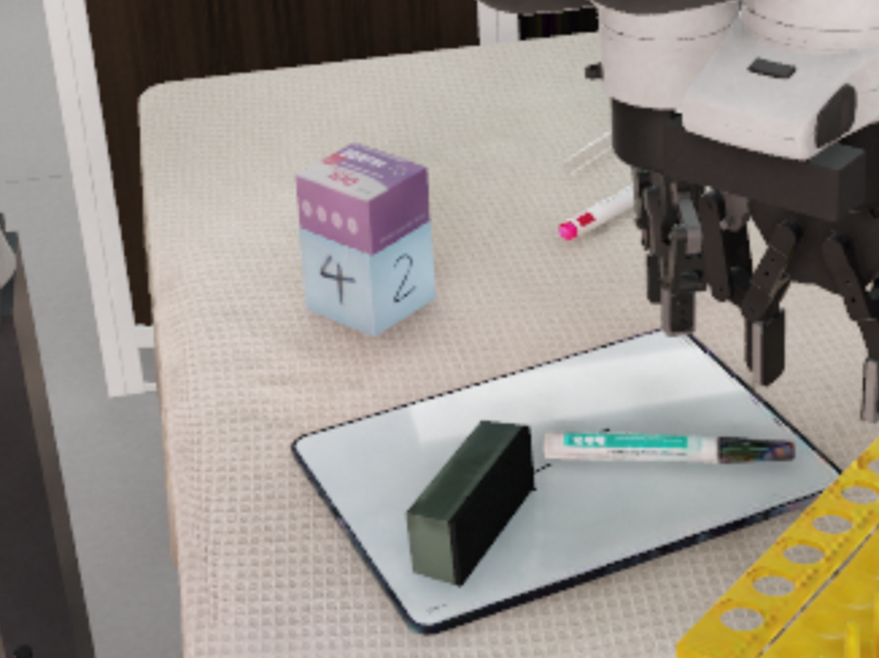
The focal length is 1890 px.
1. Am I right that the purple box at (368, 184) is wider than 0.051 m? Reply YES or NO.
YES
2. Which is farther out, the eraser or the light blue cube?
light blue cube
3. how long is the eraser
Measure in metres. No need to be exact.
0.1
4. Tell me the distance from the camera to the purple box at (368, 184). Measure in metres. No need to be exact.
1.3
